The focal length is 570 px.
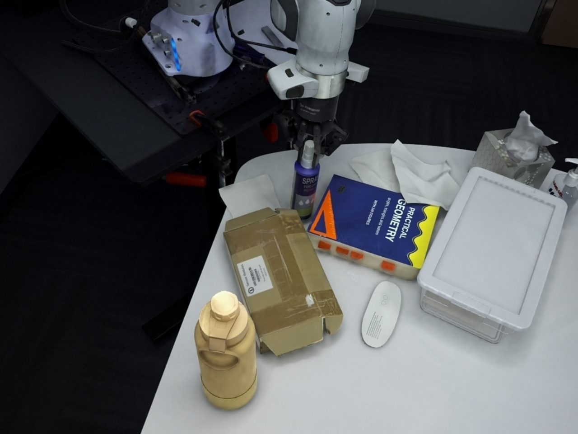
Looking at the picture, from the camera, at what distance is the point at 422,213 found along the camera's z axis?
119.8 centimetres

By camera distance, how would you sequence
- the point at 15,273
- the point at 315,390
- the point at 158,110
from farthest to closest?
the point at 15,273 → the point at 158,110 → the point at 315,390

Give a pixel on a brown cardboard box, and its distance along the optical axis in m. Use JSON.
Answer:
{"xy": [291, 312], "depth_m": 1.019}

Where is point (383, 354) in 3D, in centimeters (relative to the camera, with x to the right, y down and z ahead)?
(17.3, 25.1, 104.0)

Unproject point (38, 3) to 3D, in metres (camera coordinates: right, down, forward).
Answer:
(-0.630, -0.537, 1.432)

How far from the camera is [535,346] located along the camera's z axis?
3.484 ft

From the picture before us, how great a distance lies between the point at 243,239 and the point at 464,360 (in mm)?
473

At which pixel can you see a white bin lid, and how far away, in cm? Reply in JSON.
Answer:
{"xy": [475, 264], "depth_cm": 103.7}

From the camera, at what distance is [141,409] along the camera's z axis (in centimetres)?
168.0

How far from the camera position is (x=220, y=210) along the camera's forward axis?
1578 millimetres

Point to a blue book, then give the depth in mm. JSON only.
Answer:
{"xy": [361, 235], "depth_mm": 1153}

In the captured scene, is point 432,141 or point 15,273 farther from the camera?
point 432,141

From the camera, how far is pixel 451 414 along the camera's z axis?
3.197ft

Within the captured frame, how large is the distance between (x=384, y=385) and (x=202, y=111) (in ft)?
2.19

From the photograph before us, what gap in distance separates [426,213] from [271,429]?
1.788ft

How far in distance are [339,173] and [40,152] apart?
1.46 meters

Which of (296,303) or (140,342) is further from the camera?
(140,342)

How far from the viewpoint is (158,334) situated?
1.75 meters

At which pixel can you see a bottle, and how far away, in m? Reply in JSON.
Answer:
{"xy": [308, 181], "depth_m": 1.117}

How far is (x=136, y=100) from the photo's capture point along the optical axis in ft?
4.12

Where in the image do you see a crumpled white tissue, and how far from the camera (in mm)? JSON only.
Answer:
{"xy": [437, 181], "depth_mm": 1291}

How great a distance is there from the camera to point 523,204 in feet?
3.73
